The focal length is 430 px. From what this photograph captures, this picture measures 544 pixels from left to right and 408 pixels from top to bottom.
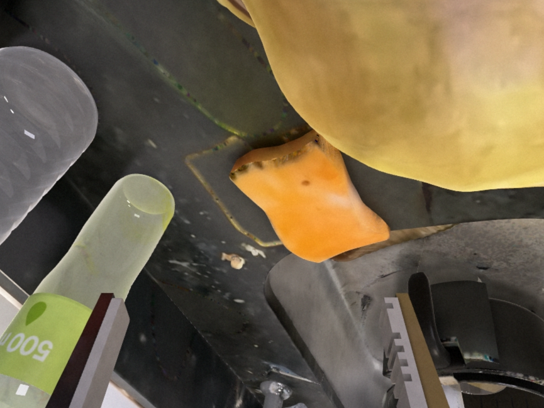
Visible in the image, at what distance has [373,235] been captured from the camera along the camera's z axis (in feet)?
1.087

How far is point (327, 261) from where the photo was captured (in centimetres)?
61.0

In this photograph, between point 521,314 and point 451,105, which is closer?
point 451,105

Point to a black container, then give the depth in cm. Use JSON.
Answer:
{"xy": [485, 349], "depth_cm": 49.6}

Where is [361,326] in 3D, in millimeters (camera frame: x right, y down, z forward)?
(146, 199, 706)

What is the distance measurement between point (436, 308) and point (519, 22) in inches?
19.86

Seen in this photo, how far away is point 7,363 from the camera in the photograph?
0.820 feet

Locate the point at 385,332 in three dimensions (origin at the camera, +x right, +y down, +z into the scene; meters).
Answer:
(0.033, 0.037, 0.125)

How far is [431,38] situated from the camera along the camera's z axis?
0.392ft

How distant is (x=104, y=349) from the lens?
11.7cm

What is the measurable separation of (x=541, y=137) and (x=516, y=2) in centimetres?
4.6

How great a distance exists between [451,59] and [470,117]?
20mm

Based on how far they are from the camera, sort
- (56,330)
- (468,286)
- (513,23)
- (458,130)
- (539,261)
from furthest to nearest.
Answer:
(468,286)
(539,261)
(56,330)
(458,130)
(513,23)

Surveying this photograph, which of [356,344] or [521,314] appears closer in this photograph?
[521,314]

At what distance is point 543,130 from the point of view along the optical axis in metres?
0.133

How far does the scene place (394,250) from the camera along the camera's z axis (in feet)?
1.908

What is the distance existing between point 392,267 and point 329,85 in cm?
50.9

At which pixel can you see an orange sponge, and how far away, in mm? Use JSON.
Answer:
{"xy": [286, 183], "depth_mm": 307}

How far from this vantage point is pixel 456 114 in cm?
13.2
